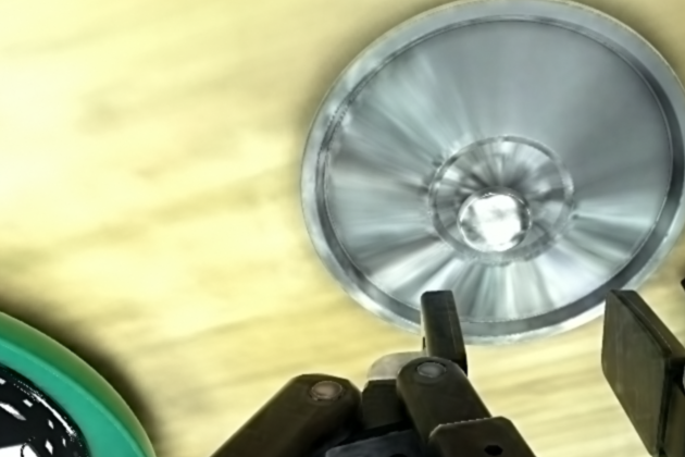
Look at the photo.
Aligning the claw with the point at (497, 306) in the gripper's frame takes 2 millimeters right and 22 millimeters down.
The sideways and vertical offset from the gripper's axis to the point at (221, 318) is 93 millimeters left and 30 millimeters down.
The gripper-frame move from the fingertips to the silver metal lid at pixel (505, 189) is 1 millimeter left, 24 millimeters up and 39 millimeters forward.
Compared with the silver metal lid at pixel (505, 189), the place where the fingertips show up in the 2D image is lower.
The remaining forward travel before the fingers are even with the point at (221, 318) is 69 millimeters.
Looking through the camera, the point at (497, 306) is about 234 millimeters away.
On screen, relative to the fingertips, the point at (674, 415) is lower.
